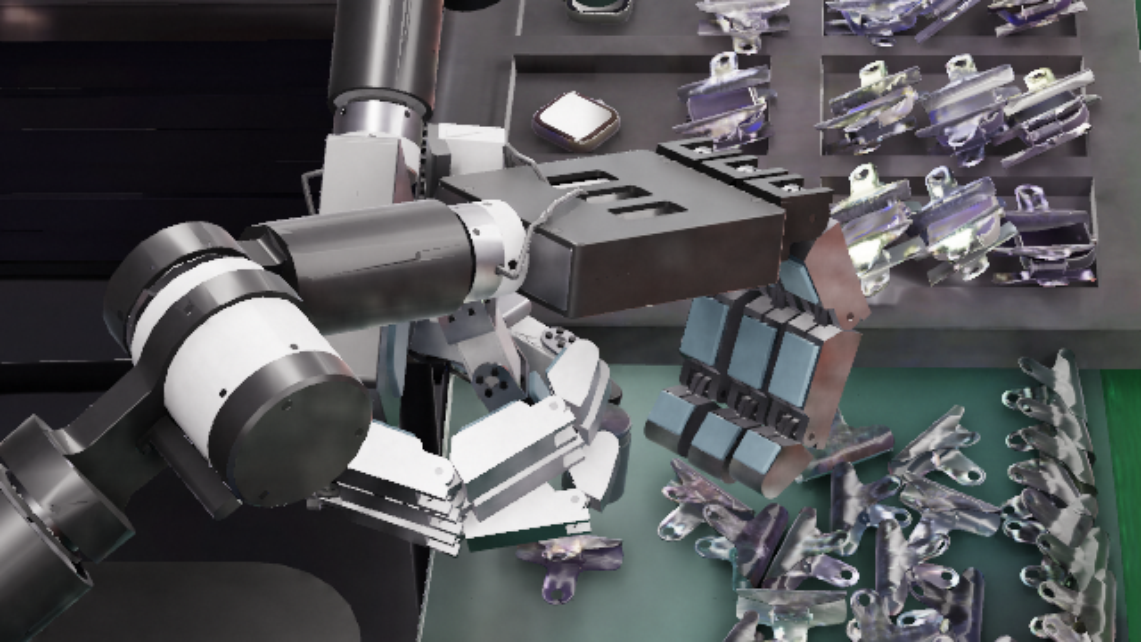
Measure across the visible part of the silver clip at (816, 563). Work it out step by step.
True size ≈ 4.0 cm
Edge pixels: (782, 545), (853, 582)
Apparent size = √((853 − 782)² + (582 − 545)²) = 80 px
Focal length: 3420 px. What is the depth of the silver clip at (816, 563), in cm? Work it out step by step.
Depth = focal length × true size ÷ apparent size = 3420 × 4.0 ÷ 80 = 171.0 cm
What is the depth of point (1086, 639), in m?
1.64
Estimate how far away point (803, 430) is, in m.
1.57
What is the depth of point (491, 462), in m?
1.51
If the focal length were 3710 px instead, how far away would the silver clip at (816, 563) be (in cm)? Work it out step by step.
Depth = focal length × true size ÷ apparent size = 3710 × 4.0 ÷ 80 = 185.5 cm
